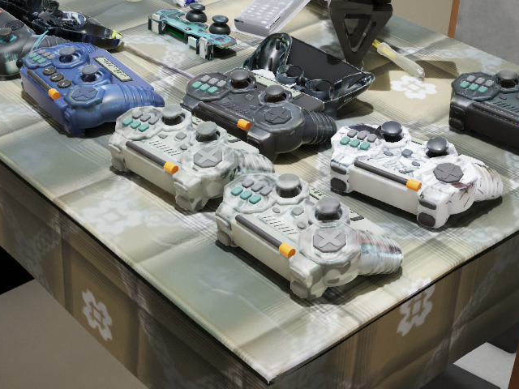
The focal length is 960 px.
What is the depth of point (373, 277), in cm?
78.9
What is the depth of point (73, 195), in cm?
88.2
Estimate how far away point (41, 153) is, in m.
0.94
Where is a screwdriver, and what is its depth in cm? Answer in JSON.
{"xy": [385, 50], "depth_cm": 112.4}
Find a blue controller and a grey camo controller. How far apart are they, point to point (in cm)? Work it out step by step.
Blue controller: pixel (82, 75), depth ~ 98.9 cm
Grey camo controller: pixel (207, 154), depth ~ 86.0 cm
Gap across the image ~ 15.8 cm
Depth gap = 98.9 - 86.0 = 12.9 cm
Total distance = sqrt(gap across the image**2 + depth gap**2) = sqrt(15.8**2 + 12.9**2) = 20.4 cm
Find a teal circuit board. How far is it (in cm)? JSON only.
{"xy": [169, 20], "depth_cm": 116.7}
